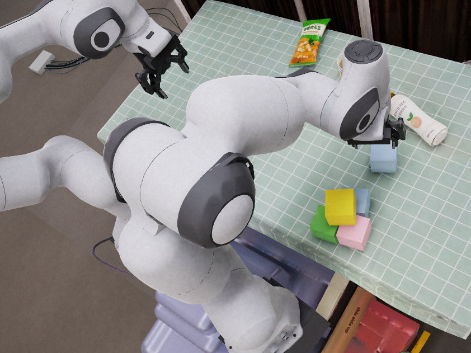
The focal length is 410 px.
Prompt: Does a 200mm opening suffice to grasp the yellow cube at (342, 207) across its width? (Y/N)
Response: Y

Prompt: The pink cube at (359, 240) from the red box at (370, 344), distance?
Response: 480mm

Prompt: Looking at this photo, what's the depth of the pink cube at (359, 240)?
Response: 1030mm

